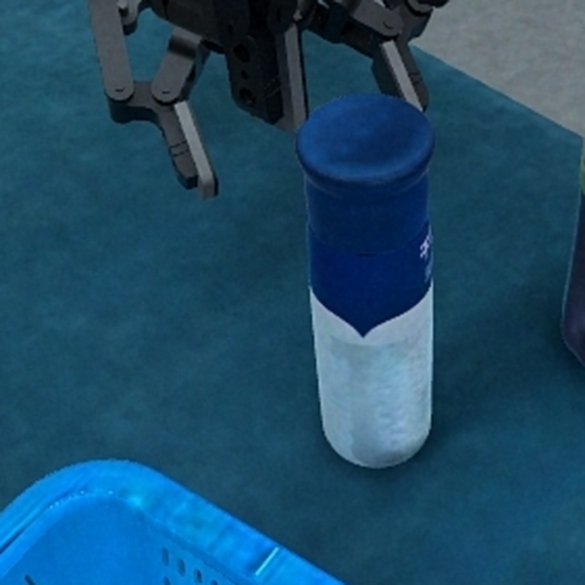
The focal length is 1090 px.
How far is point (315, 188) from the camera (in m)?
0.382
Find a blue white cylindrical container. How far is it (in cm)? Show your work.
Location: (379, 342)
Edge pixels: (314, 339), (433, 339)
Size in pixels = 433 - 314 = 119 px
True size ≈ 4.9 cm
Depth = focal length × true size / size in pixels = 1090 × 4.9 / 119 = 44.9 cm
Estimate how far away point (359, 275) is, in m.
0.400
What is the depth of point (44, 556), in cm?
37.5
